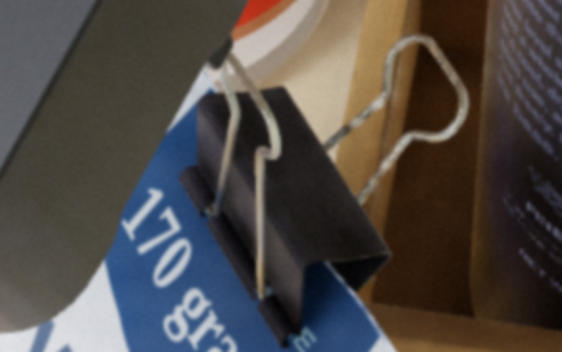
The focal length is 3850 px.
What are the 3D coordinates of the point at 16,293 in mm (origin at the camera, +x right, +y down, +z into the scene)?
(-23, 10, 338)

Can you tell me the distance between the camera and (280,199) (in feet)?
1.692

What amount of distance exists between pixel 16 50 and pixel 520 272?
0.351 meters

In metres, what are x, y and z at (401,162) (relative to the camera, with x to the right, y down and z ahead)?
(0.023, -0.003, 0.725)

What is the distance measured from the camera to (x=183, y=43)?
1.121 feet

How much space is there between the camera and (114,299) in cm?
54.5

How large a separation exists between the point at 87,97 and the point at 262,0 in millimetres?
394

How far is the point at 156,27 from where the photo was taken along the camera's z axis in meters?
0.335

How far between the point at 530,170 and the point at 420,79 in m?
0.098

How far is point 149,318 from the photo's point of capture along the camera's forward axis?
1.770 ft

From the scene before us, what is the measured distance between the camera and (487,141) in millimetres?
660

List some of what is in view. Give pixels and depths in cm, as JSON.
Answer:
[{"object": "black clip", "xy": [258, 202], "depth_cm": 51.3}]

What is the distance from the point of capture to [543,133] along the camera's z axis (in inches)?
24.82

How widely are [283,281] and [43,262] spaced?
0.184m

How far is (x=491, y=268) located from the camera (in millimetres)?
680
